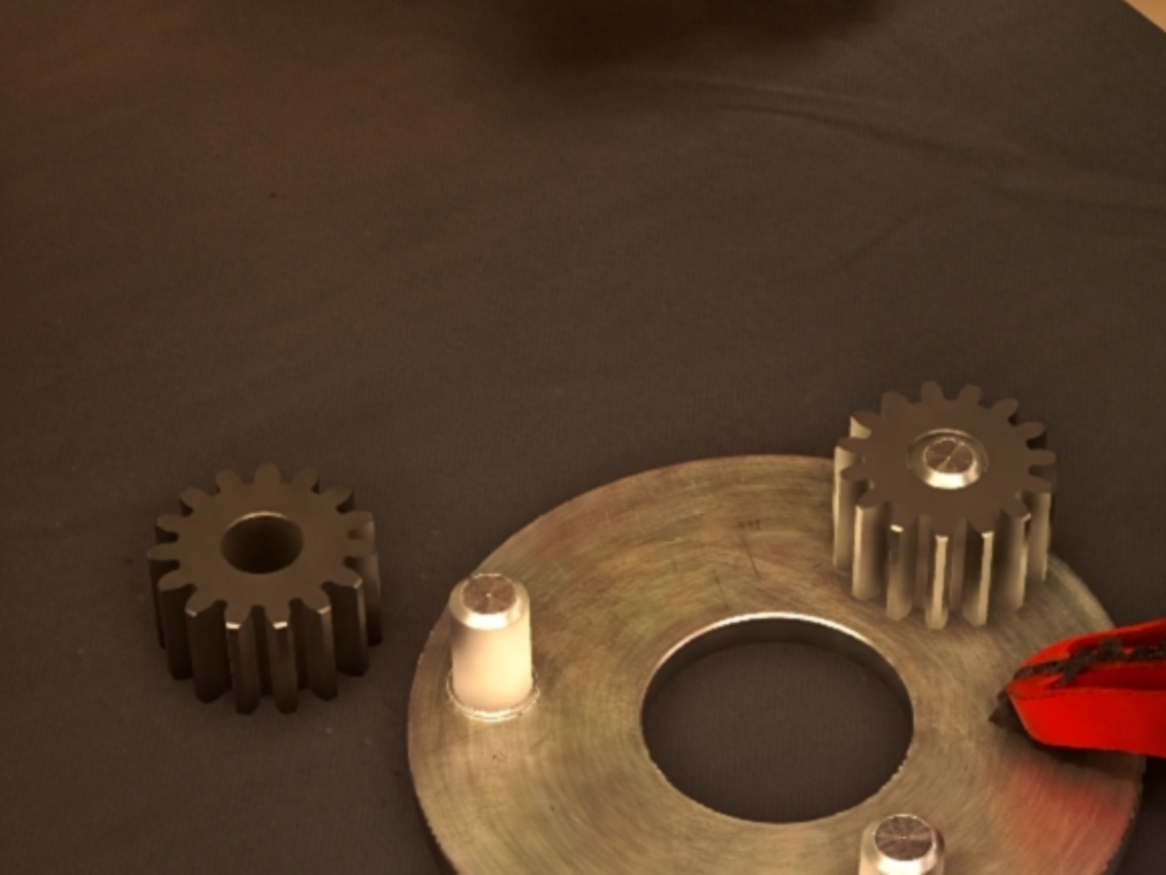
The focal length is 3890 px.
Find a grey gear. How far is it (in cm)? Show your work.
Position in the image: (296, 607)
Edge pixels: (252, 483), (283, 715)
Size in the image = sqrt((283 - 252)^2 + (715 - 483)^2) = 234 px
Real size ≈ 4.5 cm
Depth = focal length * real size / size in the image = 3890 * 4.5 / 234 = 74.8 cm
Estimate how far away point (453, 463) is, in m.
0.78
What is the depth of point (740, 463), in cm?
76.9
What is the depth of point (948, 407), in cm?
74.6
